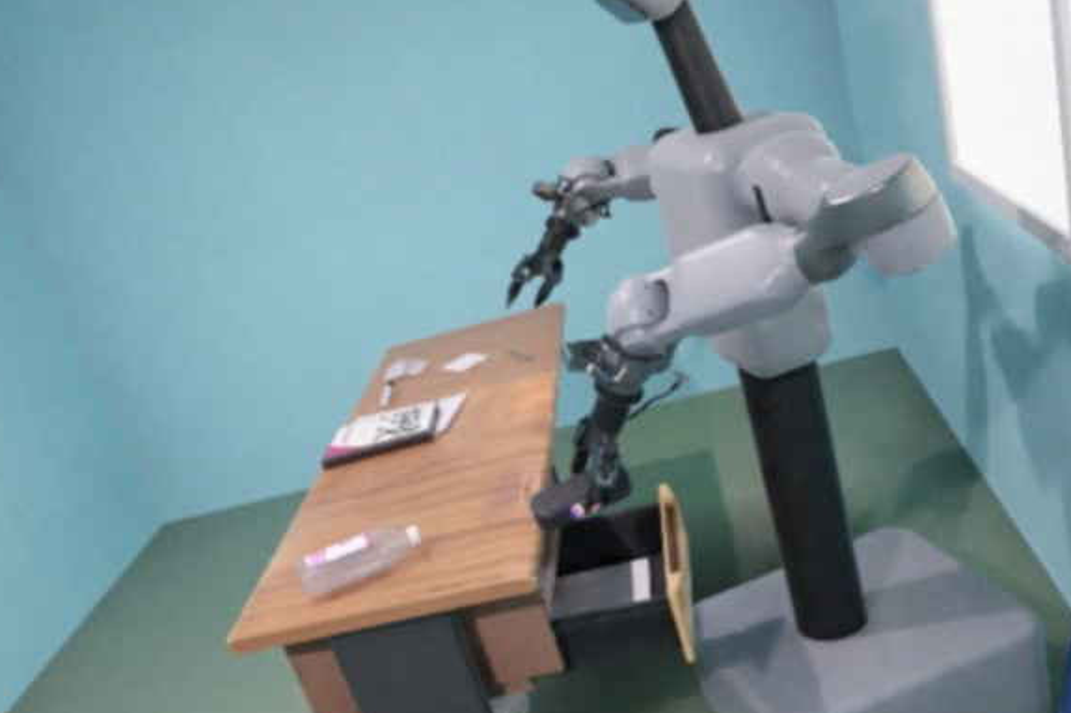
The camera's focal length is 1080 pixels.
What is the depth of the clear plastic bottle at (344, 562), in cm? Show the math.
True size ≈ 17.8 cm
Opposite edges: (299, 580), (409, 537)
Size in the image = √((409 - 299)² + (580 - 537)²) = 118 px
Depth = focal length × true size / size in the image = 1080 × 17.8 / 118 = 162.9 cm
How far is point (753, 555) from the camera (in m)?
2.791
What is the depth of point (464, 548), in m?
1.662
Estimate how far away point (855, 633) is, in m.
1.957
